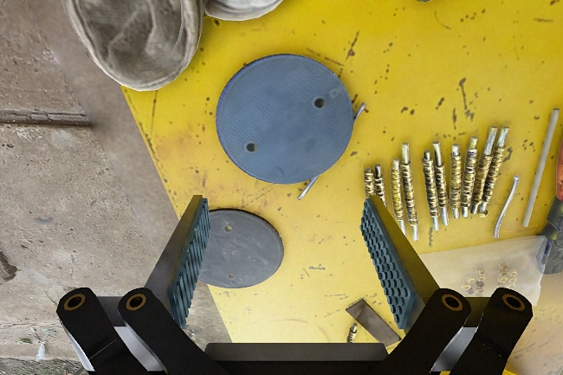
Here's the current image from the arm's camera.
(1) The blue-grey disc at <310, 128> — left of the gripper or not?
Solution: no
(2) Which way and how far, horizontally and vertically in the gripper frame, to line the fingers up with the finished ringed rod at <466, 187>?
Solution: right by 130 millimeters, down by 12 millimeters
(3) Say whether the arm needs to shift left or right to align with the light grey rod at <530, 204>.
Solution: right
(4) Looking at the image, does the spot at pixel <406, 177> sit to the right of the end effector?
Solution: yes
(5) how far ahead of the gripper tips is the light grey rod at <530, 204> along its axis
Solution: 34 millimeters
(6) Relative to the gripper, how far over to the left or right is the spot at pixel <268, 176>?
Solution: left by 10 millimeters
